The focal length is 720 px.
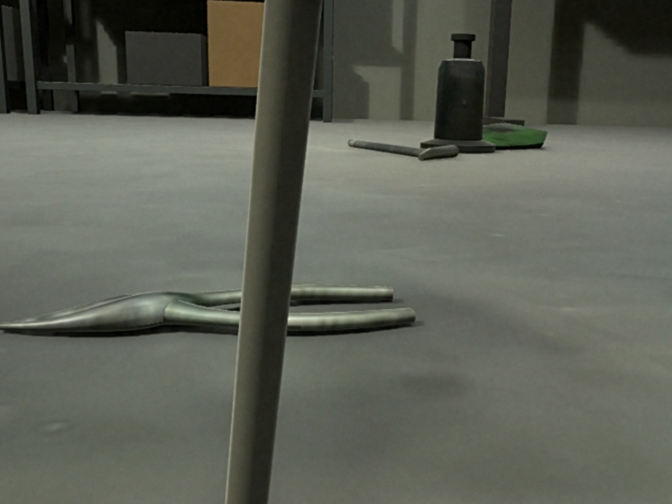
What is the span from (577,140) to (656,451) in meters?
1.765

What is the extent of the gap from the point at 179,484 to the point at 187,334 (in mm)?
123

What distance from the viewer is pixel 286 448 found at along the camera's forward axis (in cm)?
21.0

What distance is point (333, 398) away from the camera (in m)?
0.244

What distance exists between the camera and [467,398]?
9.65 inches

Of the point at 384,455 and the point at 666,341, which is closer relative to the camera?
the point at 384,455

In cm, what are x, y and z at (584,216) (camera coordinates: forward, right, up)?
(63.0, 22.1, 3.1)

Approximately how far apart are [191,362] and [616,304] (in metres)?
0.214

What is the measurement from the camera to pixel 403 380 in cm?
26.0

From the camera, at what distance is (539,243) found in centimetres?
50.8

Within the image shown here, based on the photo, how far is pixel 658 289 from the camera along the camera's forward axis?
0.388 m

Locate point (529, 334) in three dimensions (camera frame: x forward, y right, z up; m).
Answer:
(0.312, 0.085, -0.036)

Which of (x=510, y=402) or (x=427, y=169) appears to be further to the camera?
(x=427, y=169)

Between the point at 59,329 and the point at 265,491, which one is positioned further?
the point at 59,329

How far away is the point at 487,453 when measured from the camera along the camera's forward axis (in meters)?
0.206

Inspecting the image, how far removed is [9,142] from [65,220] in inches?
32.83

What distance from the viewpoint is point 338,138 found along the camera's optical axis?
1667 mm
